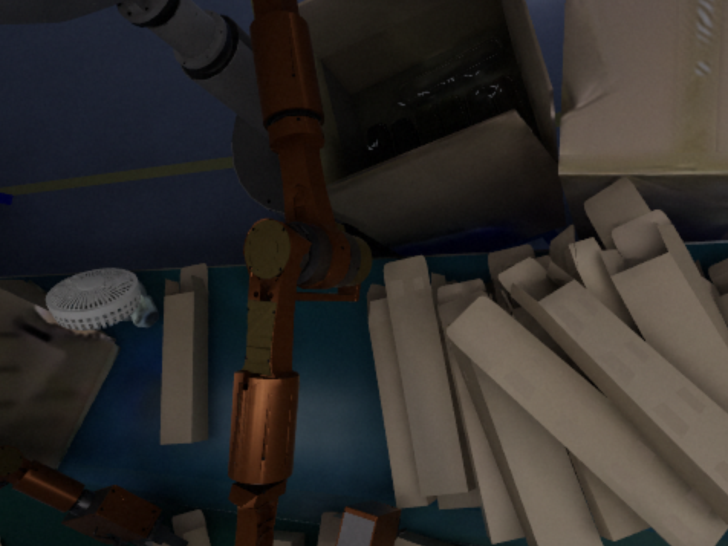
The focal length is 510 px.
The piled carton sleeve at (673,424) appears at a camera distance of 442 mm.
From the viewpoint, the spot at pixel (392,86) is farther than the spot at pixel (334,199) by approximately 366 mm.
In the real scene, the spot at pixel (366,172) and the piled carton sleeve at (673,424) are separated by 476 mm, point to point.
